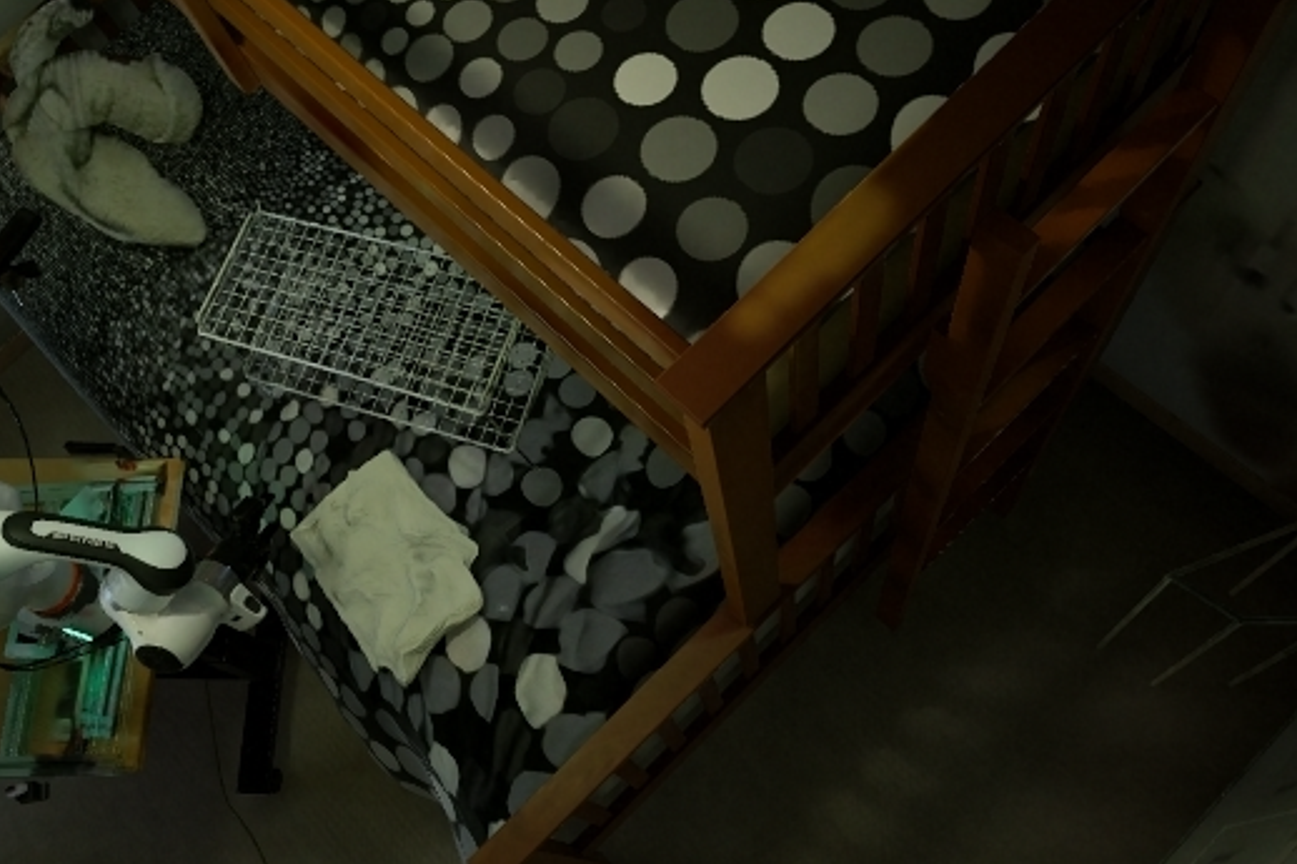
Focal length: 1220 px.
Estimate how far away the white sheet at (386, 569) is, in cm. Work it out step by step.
Real size ~ 27.3 cm
Edge pixels: (338, 614), (446, 515)
Apparent size = sqrt((446 - 338)**2 + (614 - 515)**2) = 147 px
Depth = focal length * real size / apparent size = 1220 * 27.3 / 147 = 226.6 cm
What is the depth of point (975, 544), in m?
2.807
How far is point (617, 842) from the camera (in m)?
2.733
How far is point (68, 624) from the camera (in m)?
2.208
